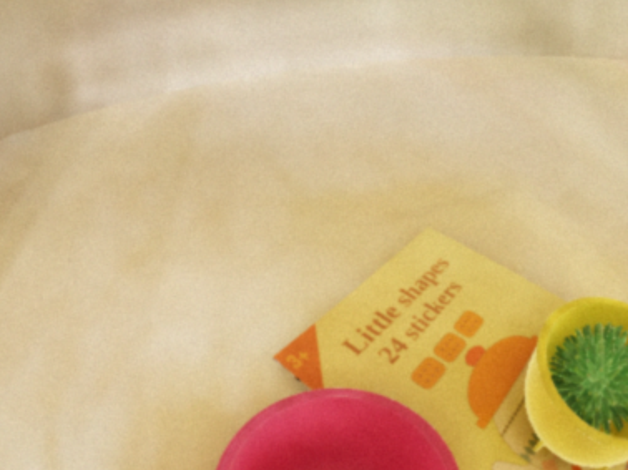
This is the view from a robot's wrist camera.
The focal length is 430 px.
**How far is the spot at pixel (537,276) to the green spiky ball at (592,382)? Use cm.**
8.4cm

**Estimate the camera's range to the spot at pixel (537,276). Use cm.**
18.5cm

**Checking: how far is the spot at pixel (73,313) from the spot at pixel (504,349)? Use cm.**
18.3cm

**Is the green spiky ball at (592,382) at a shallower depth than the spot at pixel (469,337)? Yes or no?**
yes

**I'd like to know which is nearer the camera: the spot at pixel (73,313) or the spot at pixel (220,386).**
the spot at pixel (220,386)

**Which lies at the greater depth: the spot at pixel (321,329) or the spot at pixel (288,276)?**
the spot at pixel (288,276)

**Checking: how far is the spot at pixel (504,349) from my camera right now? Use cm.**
15.1cm

